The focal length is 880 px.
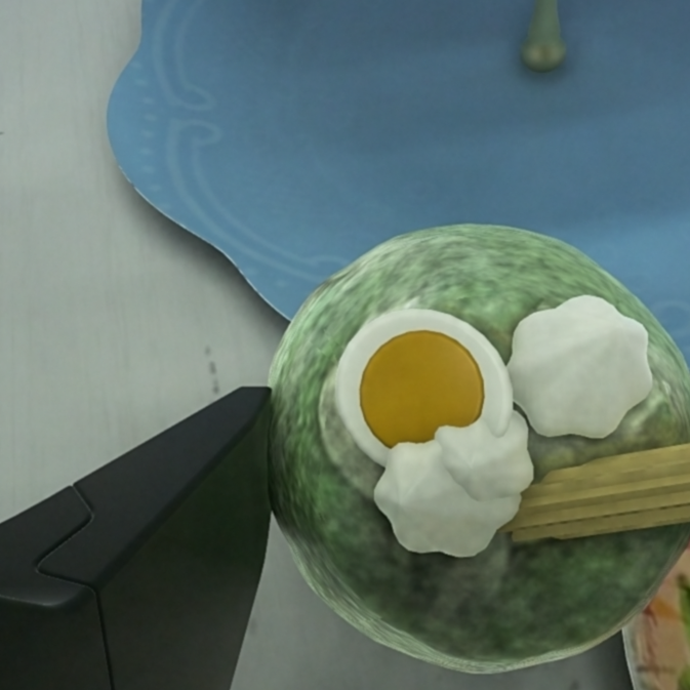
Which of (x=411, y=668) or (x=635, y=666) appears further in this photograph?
(x=411, y=668)

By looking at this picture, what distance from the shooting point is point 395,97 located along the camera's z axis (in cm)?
27.1

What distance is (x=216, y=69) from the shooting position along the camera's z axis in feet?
0.92

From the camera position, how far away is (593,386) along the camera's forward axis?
0.08 meters

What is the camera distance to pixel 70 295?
0.24 metres

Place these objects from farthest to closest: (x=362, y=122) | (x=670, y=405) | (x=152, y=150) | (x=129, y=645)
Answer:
(x=362, y=122) → (x=152, y=150) → (x=670, y=405) → (x=129, y=645)

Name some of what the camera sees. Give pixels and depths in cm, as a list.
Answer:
- green cake [495,492]: 7.9 cm

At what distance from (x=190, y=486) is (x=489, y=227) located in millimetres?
56

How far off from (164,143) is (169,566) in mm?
197

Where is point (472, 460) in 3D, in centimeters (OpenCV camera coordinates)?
(1.1, 1.0, 7.7)

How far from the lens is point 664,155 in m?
0.24

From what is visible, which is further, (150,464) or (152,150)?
(152,150)

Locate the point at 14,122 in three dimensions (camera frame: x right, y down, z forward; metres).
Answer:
(-0.108, -0.073, 0.289)

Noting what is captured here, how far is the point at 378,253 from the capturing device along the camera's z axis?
0.11m

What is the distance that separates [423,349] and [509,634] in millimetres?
29

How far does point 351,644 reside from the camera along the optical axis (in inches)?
7.02

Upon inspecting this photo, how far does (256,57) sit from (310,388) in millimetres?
220

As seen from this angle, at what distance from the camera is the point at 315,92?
0.28m
